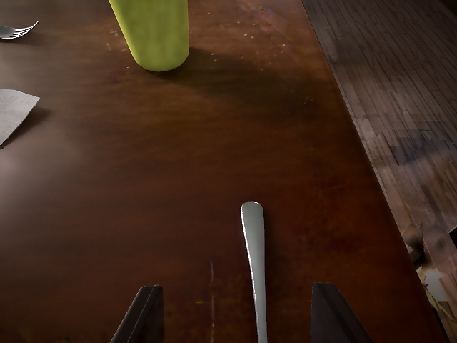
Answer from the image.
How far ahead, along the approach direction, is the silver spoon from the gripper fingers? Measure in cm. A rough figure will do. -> 10 cm.
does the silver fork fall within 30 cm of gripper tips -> No.
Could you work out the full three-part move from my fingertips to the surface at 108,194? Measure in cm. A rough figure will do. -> 9 cm left; 1 cm up; 13 cm forward.
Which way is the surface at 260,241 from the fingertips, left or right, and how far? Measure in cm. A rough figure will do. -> 2 cm right.
